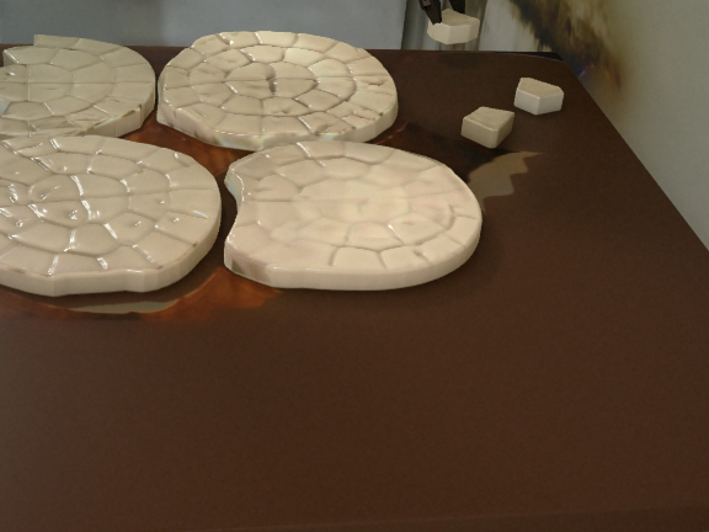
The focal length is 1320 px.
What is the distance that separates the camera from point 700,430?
3.465 feet

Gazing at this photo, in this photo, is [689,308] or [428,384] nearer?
[428,384]

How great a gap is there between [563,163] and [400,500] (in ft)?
1.95

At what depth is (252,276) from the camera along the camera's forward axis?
3.852ft

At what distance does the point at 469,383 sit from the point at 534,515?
0.504 feet

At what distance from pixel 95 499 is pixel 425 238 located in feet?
1.43

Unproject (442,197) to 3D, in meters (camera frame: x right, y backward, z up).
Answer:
(0.086, -1.297, 0.067)

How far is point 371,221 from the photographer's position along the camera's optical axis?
4.095ft

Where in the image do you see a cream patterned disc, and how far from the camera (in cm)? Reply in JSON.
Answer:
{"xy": [339, 85], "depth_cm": 149.6}

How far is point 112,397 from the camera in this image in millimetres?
1019

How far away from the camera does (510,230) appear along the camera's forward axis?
1299 millimetres

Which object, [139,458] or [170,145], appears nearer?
[139,458]

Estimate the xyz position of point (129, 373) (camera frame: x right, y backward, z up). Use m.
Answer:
(-0.178, -1.046, -0.085)

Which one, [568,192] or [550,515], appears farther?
[568,192]

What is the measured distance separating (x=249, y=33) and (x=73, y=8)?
2.486 feet

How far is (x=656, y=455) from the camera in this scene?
102.4 cm

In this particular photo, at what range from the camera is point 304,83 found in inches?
58.73

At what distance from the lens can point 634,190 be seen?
1.40m
